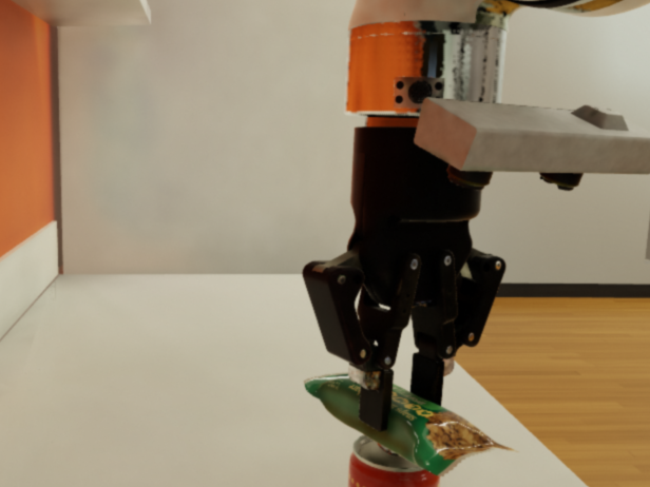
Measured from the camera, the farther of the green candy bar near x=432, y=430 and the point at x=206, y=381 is the point at x=206, y=381.
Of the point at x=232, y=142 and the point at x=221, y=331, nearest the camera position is the point at x=221, y=331.
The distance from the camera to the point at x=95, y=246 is 1.476 m.
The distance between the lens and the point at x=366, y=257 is 0.399 m.
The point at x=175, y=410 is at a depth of 0.758 m.
